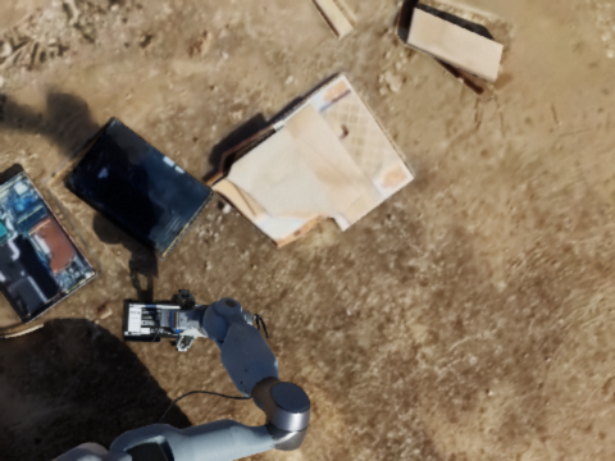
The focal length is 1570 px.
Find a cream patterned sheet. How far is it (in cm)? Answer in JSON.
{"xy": [395, 176], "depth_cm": 393.0}
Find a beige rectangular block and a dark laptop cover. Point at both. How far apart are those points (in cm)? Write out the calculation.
Beige rectangular block: pixel (483, 51), depth: about 393.4 cm
Dark laptop cover: pixel (142, 176), depth: about 388.2 cm
Offset in the image plane: about 90.2 cm
Depth offset = 393.4 - 388.2 = 5.2 cm
Straight-line distance = sqrt(offset in the image plane^2 + depth offset^2) = sqrt(90.2^2 + 5.2^2) = 90.3 cm
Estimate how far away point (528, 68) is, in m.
3.98
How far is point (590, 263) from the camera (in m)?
3.96
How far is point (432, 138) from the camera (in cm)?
394.8
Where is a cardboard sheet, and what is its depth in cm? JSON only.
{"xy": [249, 209], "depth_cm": 389.5}
